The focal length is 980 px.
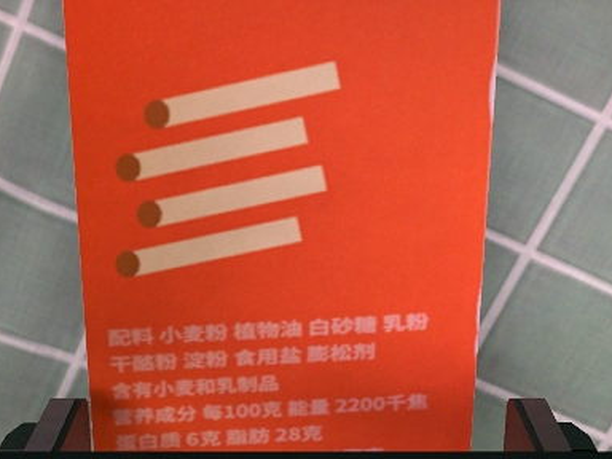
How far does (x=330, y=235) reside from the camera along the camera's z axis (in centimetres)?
19.9

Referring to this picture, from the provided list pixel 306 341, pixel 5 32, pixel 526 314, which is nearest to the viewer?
pixel 306 341

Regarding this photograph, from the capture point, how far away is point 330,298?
0.668 feet

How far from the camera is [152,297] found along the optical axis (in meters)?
0.203

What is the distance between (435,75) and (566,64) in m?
0.063

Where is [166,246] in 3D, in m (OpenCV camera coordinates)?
(-0.028, 0.003, 0.200)

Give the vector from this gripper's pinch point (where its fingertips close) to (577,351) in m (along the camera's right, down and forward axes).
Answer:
(0.074, -0.009, 0.055)

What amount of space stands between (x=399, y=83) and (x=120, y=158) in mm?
57

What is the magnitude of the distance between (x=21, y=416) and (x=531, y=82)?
0.524ft

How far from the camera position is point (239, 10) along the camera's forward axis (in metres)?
0.185

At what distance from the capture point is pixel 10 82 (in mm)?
238

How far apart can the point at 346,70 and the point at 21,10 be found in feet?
0.294

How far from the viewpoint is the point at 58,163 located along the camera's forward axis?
0.800 ft

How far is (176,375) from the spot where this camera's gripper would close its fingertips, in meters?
0.028

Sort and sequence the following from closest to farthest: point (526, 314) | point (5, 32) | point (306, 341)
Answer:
point (306, 341) < point (5, 32) < point (526, 314)

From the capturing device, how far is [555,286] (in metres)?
0.257

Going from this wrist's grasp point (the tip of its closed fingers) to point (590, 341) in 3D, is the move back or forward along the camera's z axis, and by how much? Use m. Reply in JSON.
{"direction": "forward", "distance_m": 0.054}

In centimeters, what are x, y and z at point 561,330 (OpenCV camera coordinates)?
(6.8, 2.7, 26.1)

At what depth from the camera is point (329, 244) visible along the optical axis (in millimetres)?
200

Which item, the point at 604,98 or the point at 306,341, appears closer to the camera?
the point at 306,341

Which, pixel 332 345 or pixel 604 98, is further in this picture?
pixel 604 98

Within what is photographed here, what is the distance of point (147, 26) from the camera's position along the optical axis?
186 millimetres

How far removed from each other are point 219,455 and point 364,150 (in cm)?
14.9

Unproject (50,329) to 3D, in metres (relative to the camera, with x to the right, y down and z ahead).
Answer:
(-0.067, 0.026, 0.257)

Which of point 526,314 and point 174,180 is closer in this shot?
point 174,180

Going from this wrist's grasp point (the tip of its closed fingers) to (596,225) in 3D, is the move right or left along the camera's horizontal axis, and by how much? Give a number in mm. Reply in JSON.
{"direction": "right", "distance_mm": 76}
